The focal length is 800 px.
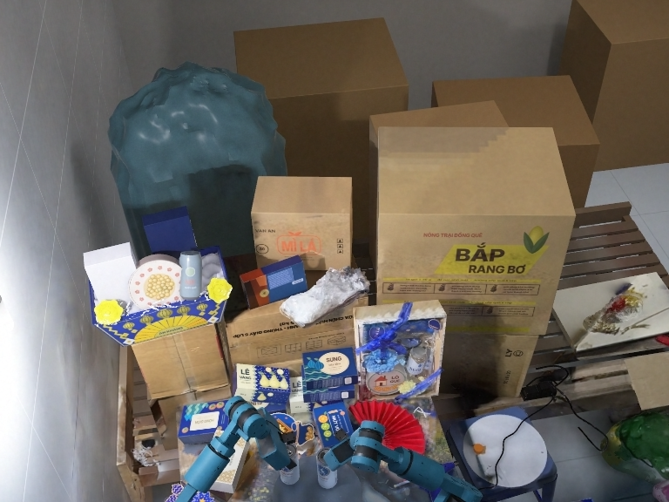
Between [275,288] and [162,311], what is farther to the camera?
[275,288]

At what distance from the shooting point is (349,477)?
2.25 meters

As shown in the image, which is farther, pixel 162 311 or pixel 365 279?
pixel 365 279

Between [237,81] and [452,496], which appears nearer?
[452,496]

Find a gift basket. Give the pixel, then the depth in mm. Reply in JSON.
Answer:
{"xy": [147, 305], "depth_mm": 2056}

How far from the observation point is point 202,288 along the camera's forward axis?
2.12m

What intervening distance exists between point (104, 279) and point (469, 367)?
120.2cm

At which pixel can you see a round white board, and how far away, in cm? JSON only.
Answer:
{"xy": [515, 463], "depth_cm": 239.7}

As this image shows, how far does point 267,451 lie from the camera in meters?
2.01

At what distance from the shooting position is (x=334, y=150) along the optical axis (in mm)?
3152

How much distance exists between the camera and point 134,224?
8.292 ft

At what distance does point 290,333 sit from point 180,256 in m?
0.45

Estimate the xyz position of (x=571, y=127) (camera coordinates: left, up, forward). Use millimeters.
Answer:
(-1007, 523, 3388)

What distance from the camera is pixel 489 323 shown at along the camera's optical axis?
94.82 inches

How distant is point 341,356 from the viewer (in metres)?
2.37

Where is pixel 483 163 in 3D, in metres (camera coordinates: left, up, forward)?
(-0.419, 0.247, 2.255)

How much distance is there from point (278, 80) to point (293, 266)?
1056mm

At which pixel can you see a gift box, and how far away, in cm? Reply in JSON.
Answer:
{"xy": [414, 349], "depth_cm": 235.4}

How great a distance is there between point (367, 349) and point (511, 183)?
62.1 centimetres

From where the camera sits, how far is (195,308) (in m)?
2.11
